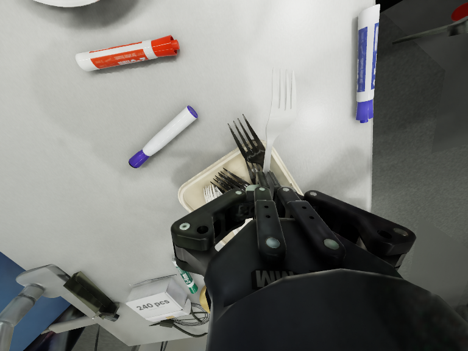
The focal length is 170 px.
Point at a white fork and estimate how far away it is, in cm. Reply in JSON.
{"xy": [279, 114], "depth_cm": 13.2}
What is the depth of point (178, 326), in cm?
48.6
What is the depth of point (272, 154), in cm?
20.7
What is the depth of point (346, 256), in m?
0.075
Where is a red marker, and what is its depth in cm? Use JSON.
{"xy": [97, 63], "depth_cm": 19.7}
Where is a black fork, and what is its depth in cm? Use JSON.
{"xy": [255, 154], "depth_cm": 20.4}
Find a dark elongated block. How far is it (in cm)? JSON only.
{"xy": [83, 290], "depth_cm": 41.0}
